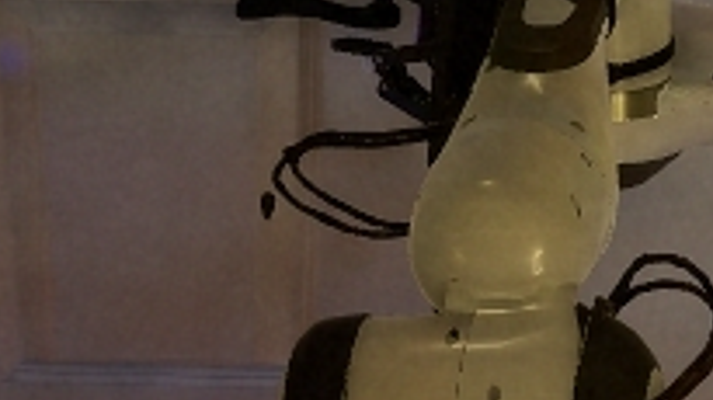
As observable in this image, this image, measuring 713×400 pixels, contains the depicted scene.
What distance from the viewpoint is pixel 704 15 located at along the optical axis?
10.139 feet

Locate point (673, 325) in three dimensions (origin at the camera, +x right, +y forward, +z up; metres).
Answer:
(0.250, 3.866, -0.099)

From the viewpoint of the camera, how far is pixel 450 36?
3.115 meters

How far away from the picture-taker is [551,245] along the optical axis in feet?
8.919

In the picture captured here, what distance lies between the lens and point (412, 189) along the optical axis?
3663 mm

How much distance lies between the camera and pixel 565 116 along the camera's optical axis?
2.819 meters

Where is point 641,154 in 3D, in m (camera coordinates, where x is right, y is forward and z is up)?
(0.177, 3.036, 0.028)

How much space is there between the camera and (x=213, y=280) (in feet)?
12.469

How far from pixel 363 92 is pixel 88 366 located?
1.731 feet

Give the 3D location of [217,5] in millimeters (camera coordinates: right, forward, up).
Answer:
(-98, 3447, 138)

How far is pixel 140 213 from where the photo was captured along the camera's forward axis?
145.86 inches

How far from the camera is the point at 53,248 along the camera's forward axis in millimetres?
3758

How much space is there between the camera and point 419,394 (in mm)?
2679
